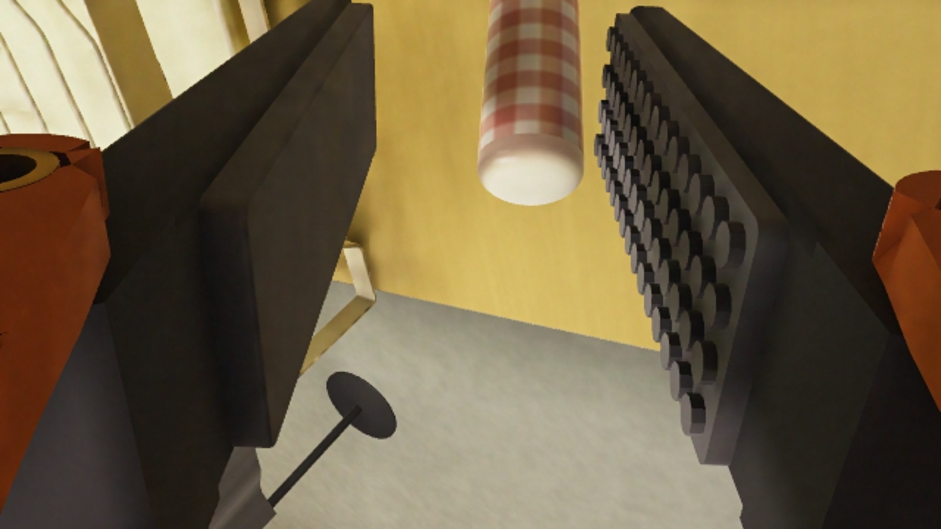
Is my end effector aligned on pixel x=249, y=37 inside 4cm? True or false?
Answer: False
Is pixel x=835, y=38 leftward or rightward of the gripper? Use a full sentence.
Answer: Relative to the gripper, pixel x=835, y=38 is on the right.
Would you say pixel x=829, y=38 is left or right of the gripper? Use a full sentence.
Answer: From the hand's current position, pixel x=829, y=38 is to the right.
Going 6.6cm along the direction the fingers point: short of pixel x=835, y=38 still? True or false?
Answer: True
What distance along the pointing axis separates the jaws from pixel x=829, y=38? Use cm. No need to be exact. Use a full sentence.
Answer: Along where the gripper points, the separation between its tips and pixel x=829, y=38 is 12cm.
